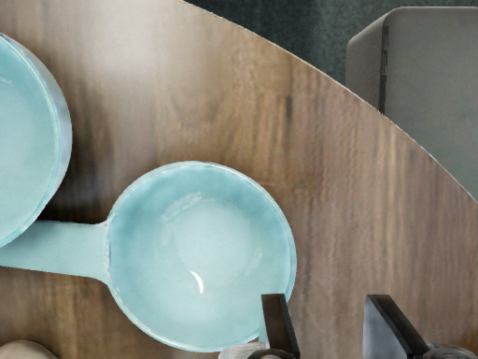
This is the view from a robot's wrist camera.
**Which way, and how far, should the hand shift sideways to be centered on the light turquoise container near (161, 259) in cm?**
Lining my fingers up with the light turquoise container near (161, 259) takes a sideways move of 6.0 centimeters left.

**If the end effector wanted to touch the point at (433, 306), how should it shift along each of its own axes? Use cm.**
In the end effector's own frame, reaching the point at (433, 306) takes a move of 7.6 centimeters right, 3.9 centimeters down and 10.4 centimeters forward.

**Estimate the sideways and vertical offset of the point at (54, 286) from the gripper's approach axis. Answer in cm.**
In the gripper's frame, pointing the fingers straight at the point at (54, 286) calls for a shift of 11.2 centimeters left and 2.6 centimeters down.

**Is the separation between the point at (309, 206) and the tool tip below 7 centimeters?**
no

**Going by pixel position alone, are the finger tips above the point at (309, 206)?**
No.

